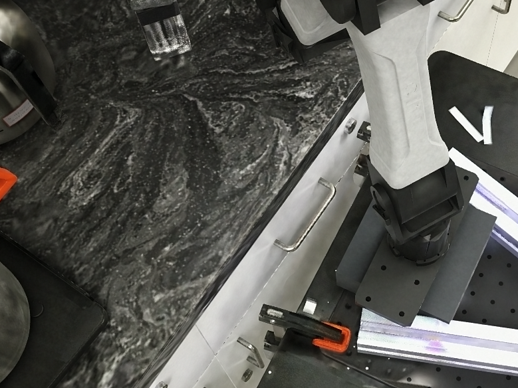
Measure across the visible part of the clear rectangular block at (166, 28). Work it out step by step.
True size ≈ 4.7 cm
Edge pixels: (144, 36), (184, 23)
Size in the image = √((184 - 144)² + (36 - 23)²) = 42 px
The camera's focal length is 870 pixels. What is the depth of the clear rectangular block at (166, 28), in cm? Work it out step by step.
Depth = focal length × true size / size in the image = 870 × 4.7 / 42 = 97.4 cm
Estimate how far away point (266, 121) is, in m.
0.998
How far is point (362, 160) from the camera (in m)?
1.165
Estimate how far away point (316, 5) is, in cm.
80.8
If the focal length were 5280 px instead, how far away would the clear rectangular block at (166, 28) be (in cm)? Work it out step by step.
Depth = focal length × true size / size in the image = 5280 × 4.7 / 42 = 590.9 cm
